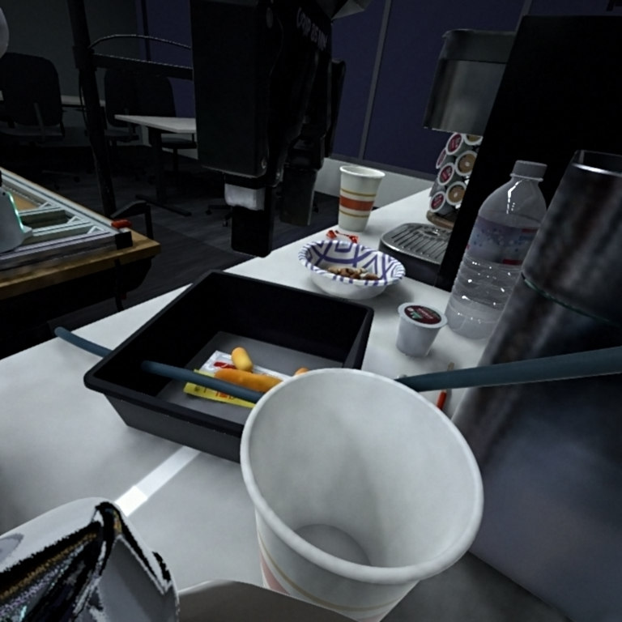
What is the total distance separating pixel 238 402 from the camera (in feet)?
0.958

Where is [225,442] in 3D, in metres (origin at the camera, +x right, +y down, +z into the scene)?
(-0.055, 0.085, 0.231)

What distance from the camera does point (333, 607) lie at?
122 mm

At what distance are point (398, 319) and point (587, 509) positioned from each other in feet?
0.965

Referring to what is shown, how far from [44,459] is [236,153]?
234 mm

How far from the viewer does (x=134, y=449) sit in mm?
248

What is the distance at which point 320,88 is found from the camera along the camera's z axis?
195 millimetres

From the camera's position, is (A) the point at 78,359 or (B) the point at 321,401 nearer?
(B) the point at 321,401

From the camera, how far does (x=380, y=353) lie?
14.96 inches

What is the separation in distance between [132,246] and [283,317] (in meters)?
0.610

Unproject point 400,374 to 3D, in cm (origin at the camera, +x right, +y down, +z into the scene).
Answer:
(8.8, 6.3, 35.1)

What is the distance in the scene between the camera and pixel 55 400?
0.905 ft

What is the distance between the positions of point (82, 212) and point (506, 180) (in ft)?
2.961

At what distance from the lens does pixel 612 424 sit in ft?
0.479

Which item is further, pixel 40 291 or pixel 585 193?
pixel 40 291

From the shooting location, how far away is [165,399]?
0.941 ft
